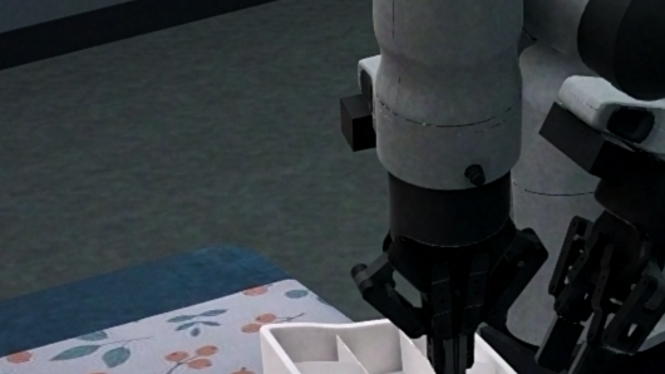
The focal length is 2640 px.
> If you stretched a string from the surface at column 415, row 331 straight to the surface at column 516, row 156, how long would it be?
about 0.14 m
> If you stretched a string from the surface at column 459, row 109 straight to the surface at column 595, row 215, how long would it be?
about 0.77 m
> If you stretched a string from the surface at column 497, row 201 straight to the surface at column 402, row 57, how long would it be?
about 0.12 m
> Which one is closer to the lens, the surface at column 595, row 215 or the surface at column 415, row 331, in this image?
the surface at column 415, row 331
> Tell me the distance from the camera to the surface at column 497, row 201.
about 1.59 m
